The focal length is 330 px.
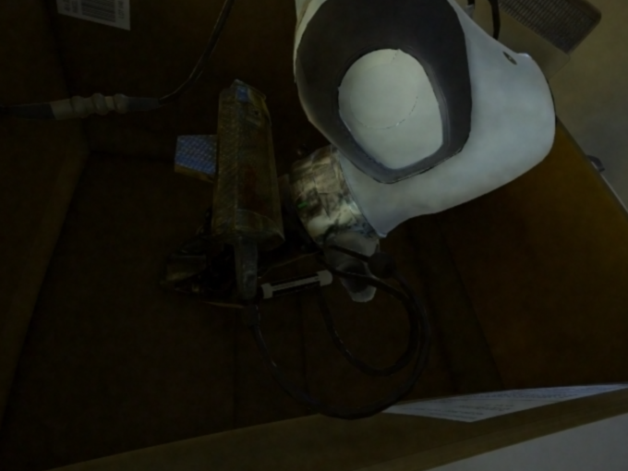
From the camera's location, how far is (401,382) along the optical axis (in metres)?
0.405

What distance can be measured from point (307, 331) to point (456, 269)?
213 mm

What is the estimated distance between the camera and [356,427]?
177mm

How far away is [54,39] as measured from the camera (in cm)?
27.4

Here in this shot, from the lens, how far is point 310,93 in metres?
0.172

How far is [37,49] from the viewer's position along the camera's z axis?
0.247 m

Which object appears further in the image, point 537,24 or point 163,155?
point 537,24

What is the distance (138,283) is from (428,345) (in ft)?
1.027

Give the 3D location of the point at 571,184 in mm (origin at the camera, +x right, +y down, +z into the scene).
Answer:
(240, -48, 309)

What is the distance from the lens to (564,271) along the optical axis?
30.9 centimetres

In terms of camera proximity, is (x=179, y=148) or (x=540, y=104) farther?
(x=179, y=148)

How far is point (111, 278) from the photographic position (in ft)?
1.139

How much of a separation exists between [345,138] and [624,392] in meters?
0.210

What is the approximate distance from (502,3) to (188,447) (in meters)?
1.904

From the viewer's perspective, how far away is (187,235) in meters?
0.401

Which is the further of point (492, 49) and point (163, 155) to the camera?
point (163, 155)

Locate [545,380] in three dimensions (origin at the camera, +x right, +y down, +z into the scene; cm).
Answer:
(21.7, 13.6, 31.7)
